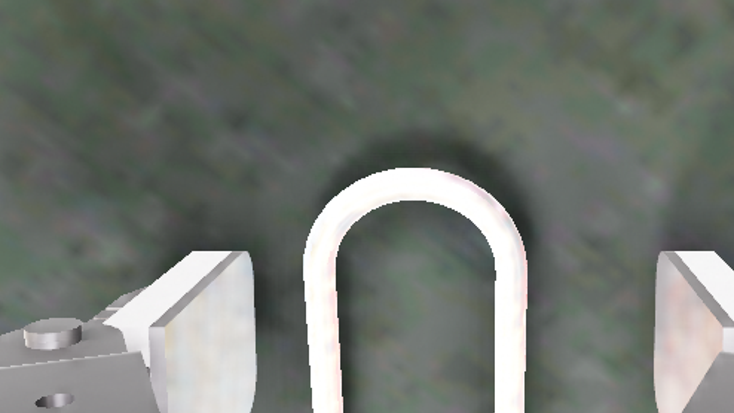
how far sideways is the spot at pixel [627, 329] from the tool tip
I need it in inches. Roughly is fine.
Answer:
That's 1 in right.
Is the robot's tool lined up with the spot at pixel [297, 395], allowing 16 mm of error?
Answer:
No.
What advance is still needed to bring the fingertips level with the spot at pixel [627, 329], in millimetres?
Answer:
13 mm more.
